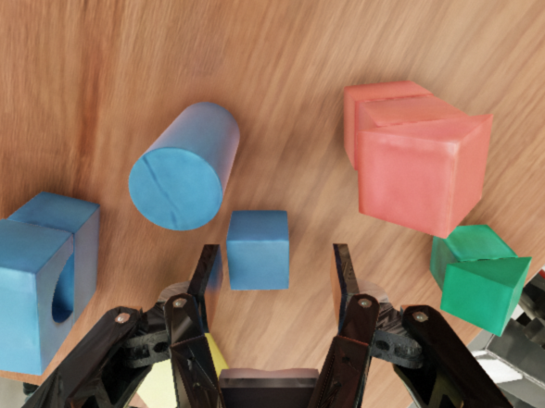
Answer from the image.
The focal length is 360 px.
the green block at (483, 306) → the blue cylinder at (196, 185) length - 14.0cm
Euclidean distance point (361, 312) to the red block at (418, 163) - 5.8cm
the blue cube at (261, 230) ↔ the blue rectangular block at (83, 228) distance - 8.3cm
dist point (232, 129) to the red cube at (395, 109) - 6.7cm
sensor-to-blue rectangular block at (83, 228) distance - 17.4cm
